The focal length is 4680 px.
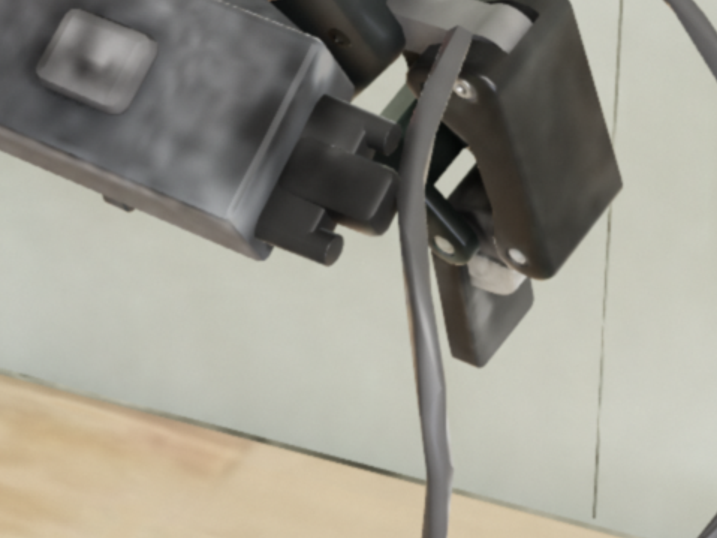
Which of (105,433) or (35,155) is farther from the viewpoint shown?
(105,433)

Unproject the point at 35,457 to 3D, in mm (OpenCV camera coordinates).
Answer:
(-105, 61, 1512)

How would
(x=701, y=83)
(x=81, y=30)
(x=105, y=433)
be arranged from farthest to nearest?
(x=105, y=433) > (x=701, y=83) > (x=81, y=30)

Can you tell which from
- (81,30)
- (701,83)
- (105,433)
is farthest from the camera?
(105,433)

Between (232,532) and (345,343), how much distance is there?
0.070m

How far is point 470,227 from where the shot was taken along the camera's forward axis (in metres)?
0.935

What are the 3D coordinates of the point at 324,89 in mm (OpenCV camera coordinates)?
(-6, -31, 803)

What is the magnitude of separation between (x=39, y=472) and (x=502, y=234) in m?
0.607

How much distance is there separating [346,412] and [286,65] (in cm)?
70.8

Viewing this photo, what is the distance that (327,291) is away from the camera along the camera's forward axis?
1.466 m

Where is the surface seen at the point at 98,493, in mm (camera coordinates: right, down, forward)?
(-84, 72, 1500)

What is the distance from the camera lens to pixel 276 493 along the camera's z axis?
4.922ft

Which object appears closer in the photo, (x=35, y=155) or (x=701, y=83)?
(x=35, y=155)

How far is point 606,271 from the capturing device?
141.5cm

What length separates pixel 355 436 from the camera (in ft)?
4.944

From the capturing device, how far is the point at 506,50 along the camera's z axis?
0.888 metres

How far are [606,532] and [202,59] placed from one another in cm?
70.7

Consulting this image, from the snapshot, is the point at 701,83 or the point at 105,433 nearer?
the point at 701,83

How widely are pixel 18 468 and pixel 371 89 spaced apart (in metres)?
0.197

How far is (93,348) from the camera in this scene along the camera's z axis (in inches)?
59.99

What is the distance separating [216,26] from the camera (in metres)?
0.804

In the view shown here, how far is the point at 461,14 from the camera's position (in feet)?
2.941

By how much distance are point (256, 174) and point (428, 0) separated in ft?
0.387
